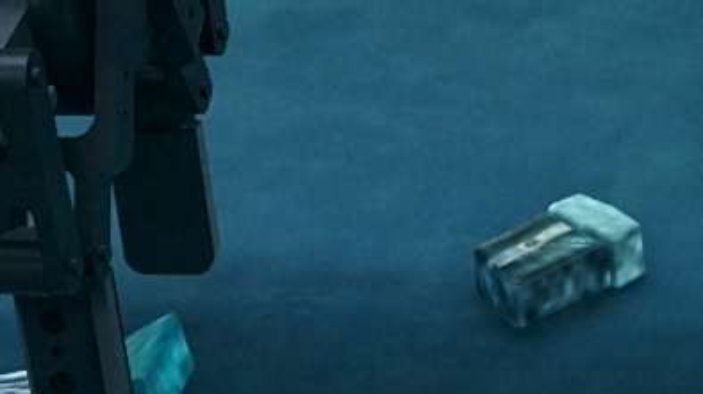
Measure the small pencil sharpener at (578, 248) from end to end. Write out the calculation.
Physical size ≈ 4.1 cm
Opposite edges: (478, 294), (637, 222)
Size in the image = √((637 - 478)² + (294 - 222)²) = 175 px
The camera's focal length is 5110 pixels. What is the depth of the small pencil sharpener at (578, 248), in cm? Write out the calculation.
Distance from the camera = focal length · physical size / size in the image = 5110 · 4.1 / 175 = 119.7 cm
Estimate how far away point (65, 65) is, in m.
1.107
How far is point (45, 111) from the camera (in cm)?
108.4
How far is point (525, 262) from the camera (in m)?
1.190
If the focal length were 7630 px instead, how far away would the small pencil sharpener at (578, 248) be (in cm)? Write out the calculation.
Distance from the camera = focal length · physical size / size in the image = 7630 · 4.1 / 175 = 178.8 cm
